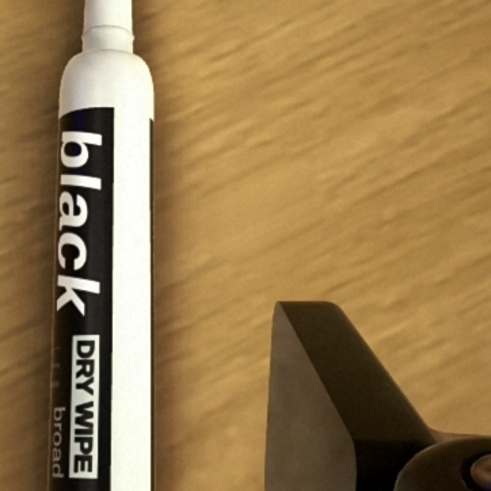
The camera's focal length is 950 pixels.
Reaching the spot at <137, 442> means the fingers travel 9 millimetres right, 28 millimetres down and 48 millimetres forward.
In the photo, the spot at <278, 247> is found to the right of the gripper.
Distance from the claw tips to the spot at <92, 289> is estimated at 57 millimetres.
